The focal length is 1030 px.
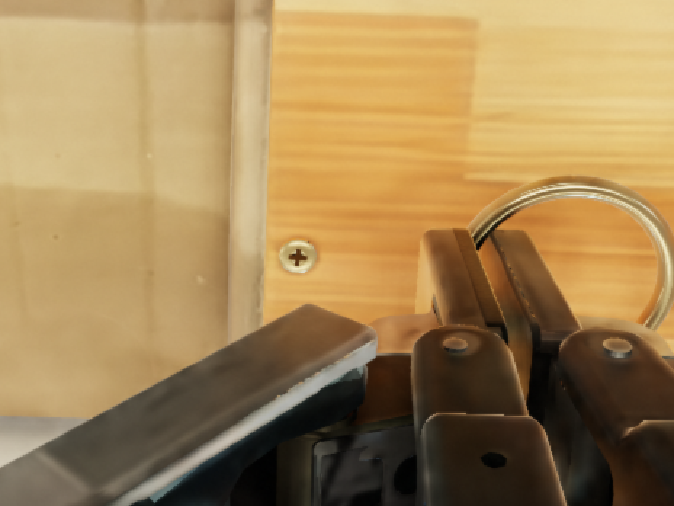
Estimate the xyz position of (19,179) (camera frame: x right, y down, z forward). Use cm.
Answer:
(-8.9, -2.1, 28.5)

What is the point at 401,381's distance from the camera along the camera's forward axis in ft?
0.420

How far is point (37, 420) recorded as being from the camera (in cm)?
33.7

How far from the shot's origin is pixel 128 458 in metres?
0.095

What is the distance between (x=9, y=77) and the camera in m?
0.268

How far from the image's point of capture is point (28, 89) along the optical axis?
0.887ft

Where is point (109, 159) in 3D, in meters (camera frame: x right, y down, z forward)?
(-0.063, -0.026, 0.283)

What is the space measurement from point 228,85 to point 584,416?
175mm

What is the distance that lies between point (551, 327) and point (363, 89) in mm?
67

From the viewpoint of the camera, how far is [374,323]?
0.141 m

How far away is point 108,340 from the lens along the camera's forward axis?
316 millimetres

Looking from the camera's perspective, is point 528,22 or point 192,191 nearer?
point 528,22

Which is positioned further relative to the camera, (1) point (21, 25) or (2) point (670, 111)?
(1) point (21, 25)

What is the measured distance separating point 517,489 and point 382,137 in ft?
0.344

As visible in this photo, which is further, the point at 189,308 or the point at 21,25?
the point at 189,308

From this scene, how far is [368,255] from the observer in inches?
7.77

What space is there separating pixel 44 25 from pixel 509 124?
13.3 centimetres
